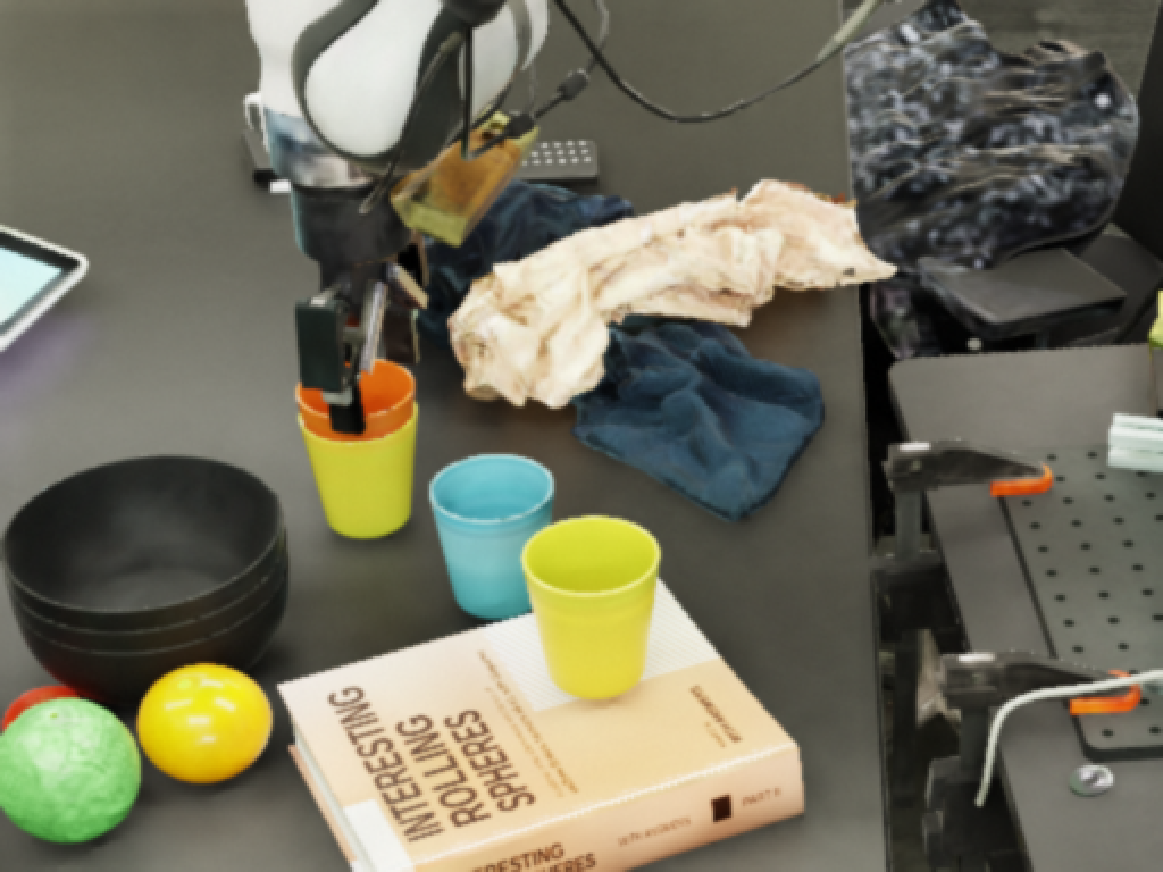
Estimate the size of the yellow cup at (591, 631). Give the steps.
True size ≈ 10.5 cm
Edges: (591, 516), (591, 698)
Size in pixels = 698 − 516 = 182 px
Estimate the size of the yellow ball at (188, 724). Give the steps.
True size ≈ 7.6 cm
Edges: (139, 724), (272, 724)
Size in pixels = 272 − 139 = 133 px
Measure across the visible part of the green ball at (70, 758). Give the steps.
True size ≈ 8.0 cm
Edges: (70, 697), (70, 842)
Size in pixels = 842 − 697 = 145 px
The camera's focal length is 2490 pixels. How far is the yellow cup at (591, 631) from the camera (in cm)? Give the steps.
Depth = focal length × true size / size in pixels = 2490 × 10.5 / 182 = 143.7 cm
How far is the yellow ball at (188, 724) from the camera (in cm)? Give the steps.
Depth = focal length × true size / size in pixels = 2490 × 7.6 / 133 = 142.3 cm
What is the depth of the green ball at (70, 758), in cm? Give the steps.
Depth = focal length × true size / size in pixels = 2490 × 8.0 / 145 = 137.4 cm
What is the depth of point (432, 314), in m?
1.837
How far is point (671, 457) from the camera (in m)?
1.716
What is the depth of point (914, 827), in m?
2.483
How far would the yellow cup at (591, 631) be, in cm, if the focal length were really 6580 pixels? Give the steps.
Depth = focal length × true size / size in pixels = 6580 × 10.5 / 182 = 379.6 cm
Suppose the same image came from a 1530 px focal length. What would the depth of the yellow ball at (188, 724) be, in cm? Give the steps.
Depth = focal length × true size / size in pixels = 1530 × 7.6 / 133 = 87.4 cm
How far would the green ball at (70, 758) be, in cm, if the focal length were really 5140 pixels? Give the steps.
Depth = focal length × true size / size in pixels = 5140 × 8.0 / 145 = 283.6 cm
